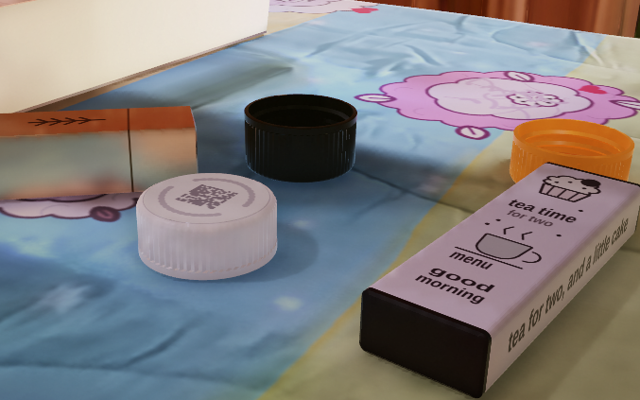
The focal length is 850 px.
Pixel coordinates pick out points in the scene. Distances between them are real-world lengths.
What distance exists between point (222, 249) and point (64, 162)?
57mm

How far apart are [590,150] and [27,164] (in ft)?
0.486

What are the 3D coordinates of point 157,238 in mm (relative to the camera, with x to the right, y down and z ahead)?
(-33, 8, 172)

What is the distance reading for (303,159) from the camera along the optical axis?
216 mm

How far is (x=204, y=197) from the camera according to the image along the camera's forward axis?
0.592 feet

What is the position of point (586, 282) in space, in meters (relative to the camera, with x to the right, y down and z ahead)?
(0.054, 0.017, 0.172)

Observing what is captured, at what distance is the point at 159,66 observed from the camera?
1.042 feet

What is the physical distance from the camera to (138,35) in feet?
0.991

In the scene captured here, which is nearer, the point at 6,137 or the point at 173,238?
the point at 173,238

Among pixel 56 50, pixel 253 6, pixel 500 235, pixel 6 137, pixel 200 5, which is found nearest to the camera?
pixel 500 235

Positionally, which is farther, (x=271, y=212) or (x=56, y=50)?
(x=56, y=50)

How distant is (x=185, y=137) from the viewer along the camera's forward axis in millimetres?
208

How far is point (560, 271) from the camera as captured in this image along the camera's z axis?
155 mm

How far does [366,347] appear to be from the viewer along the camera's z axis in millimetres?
149

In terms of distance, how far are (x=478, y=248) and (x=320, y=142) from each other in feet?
0.220

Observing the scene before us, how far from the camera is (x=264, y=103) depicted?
0.772 ft

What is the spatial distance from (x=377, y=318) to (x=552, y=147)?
11.2cm
